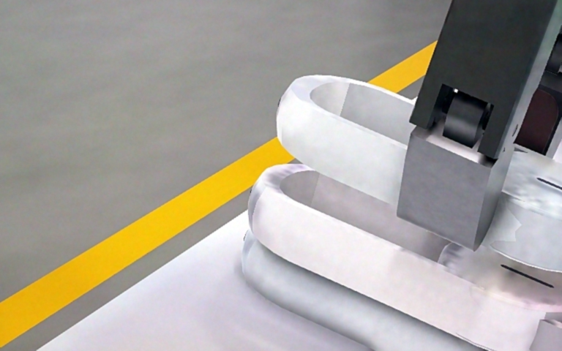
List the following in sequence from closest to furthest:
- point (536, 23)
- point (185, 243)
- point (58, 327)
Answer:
point (536, 23) → point (58, 327) → point (185, 243)

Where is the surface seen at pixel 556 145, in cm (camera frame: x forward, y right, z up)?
(73.6, 11.9, 1.3)

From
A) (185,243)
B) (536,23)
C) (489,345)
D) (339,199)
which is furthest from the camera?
(185,243)

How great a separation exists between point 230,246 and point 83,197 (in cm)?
184.8

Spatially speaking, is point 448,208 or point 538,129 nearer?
point 448,208

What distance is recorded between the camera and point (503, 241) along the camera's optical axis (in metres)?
0.668

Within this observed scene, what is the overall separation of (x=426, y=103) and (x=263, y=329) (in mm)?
140

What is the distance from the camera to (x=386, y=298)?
69.7cm

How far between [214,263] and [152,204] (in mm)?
1896

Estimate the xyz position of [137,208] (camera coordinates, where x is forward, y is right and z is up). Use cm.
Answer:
(261.2, -22.1, -5.0)

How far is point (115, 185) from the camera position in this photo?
8.750 ft

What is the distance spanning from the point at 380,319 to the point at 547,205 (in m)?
0.090

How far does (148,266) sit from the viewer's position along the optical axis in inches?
96.09

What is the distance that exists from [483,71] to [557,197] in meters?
0.091

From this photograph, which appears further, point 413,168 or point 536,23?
point 413,168

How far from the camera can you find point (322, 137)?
0.688m

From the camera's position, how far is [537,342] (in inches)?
26.80

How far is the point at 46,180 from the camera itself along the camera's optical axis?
2.615 meters

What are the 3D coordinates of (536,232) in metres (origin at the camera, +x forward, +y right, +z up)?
(0.662, 0.099, -0.022)

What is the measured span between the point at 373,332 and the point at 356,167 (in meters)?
0.073

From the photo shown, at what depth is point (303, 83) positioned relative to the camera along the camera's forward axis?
0.716 meters

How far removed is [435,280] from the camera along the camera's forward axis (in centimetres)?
68.5
